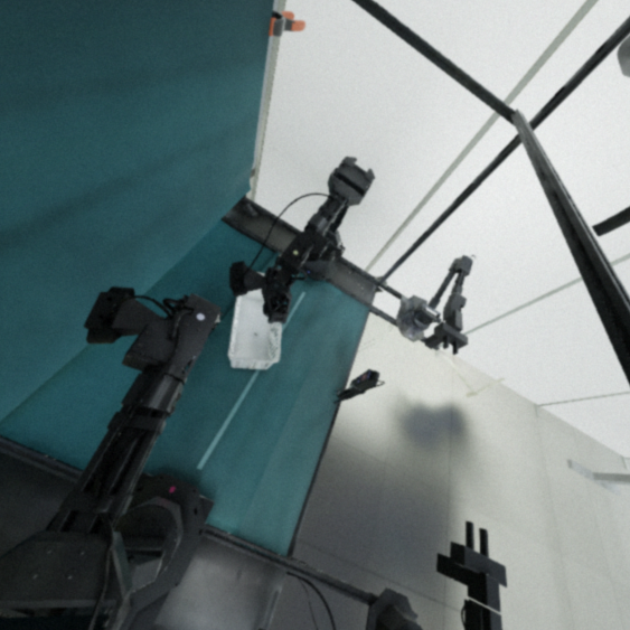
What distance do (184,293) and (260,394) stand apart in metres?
0.414

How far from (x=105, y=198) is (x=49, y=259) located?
0.501 feet

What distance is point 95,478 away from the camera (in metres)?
0.216

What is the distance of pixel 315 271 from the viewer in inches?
38.76

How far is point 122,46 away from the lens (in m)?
0.395

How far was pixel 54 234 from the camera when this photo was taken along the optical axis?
451 mm

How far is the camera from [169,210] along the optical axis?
0.684 metres

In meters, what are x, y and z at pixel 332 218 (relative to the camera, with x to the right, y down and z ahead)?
(0.045, -0.230, 0.574)

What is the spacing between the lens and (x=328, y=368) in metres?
0.844

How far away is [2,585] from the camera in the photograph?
166 mm

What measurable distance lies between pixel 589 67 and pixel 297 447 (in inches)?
44.62

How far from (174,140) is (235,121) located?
25.6 centimetres

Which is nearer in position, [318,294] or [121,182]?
[121,182]

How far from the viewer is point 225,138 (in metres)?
0.735

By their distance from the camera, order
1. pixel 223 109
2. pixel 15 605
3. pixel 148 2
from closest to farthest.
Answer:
pixel 15 605 < pixel 148 2 < pixel 223 109

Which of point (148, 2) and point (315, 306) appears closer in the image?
point (148, 2)

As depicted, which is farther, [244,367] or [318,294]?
[318,294]

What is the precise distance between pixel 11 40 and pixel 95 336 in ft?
1.165

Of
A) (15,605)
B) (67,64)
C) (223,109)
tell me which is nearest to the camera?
(15,605)

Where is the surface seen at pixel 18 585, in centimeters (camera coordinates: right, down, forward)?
(-19.9, 18.3, 16.7)

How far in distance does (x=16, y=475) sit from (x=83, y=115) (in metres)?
0.691

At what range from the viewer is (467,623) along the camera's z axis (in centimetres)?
41.9

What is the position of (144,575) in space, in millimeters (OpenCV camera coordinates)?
(-250, 386, 357)
